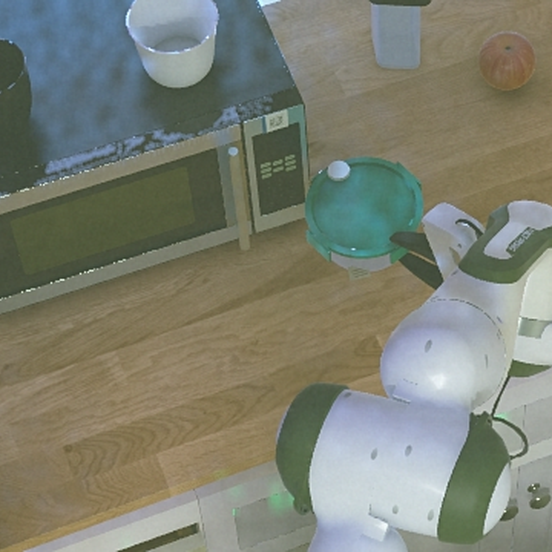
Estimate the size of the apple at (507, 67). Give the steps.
Real span ≈ 7.6 cm
Endpoints: (507, 32), (507, 90)
Span in pixels = 90 − 32 = 58 px
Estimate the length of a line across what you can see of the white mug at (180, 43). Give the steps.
Real span ≈ 9.3 cm
Endpoints: (135, 43), (214, 43)
Span in pixels = 214 − 135 = 79 px
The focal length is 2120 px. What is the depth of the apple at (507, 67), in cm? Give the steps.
Depth = focal length × real span / span in pixels = 2120 × 7.6 / 58 = 277.8 cm
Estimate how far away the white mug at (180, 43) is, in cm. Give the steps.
Depth = focal length × real span / span in pixels = 2120 × 9.3 / 79 = 249.6 cm
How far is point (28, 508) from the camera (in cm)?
250.2
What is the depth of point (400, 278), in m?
2.662
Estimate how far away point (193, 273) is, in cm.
267.3
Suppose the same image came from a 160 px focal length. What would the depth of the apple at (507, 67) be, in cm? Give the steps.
Depth = focal length × real span / span in pixels = 160 × 7.6 / 58 = 21.0 cm
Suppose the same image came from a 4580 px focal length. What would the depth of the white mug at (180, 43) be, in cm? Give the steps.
Depth = focal length × real span / span in pixels = 4580 × 9.3 / 79 = 539.2 cm
